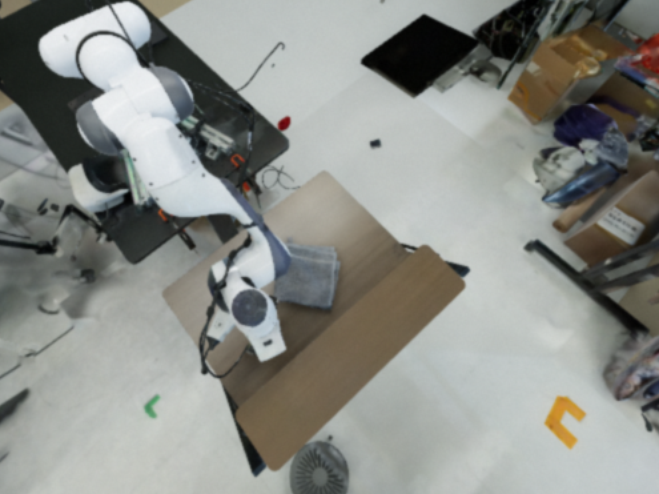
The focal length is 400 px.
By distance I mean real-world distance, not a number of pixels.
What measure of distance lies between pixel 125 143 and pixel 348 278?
705mm

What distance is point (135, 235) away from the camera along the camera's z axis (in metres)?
1.130

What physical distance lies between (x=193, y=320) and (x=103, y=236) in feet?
1.194

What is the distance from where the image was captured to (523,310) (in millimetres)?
1898

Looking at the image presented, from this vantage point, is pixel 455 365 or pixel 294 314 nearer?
pixel 294 314

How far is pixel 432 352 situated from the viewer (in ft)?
5.990

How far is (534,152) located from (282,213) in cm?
160.1

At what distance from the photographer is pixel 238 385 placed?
42.51 inches

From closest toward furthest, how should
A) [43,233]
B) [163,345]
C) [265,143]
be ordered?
1. [265,143]
2. [163,345]
3. [43,233]

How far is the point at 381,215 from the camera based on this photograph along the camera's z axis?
202.1 cm

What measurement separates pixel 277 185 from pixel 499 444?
57.79 inches

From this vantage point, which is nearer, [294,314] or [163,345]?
[294,314]

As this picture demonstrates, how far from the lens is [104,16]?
797mm

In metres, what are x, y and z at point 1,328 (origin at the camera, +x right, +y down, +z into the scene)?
(-1.475, 0.357, 1.778)

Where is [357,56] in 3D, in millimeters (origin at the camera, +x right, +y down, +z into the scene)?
(170, -1175, 2351)

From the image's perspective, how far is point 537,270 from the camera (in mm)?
1960

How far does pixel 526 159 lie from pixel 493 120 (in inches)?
11.08

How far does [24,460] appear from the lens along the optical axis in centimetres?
163.2

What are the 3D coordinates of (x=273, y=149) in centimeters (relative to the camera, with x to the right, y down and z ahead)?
(-17.9, -31.2, 123.5)

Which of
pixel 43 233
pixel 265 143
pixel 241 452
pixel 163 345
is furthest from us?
pixel 43 233

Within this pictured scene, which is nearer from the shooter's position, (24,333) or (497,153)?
(24,333)

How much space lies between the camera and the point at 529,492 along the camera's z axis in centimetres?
168.3

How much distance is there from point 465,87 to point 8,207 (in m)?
2.573
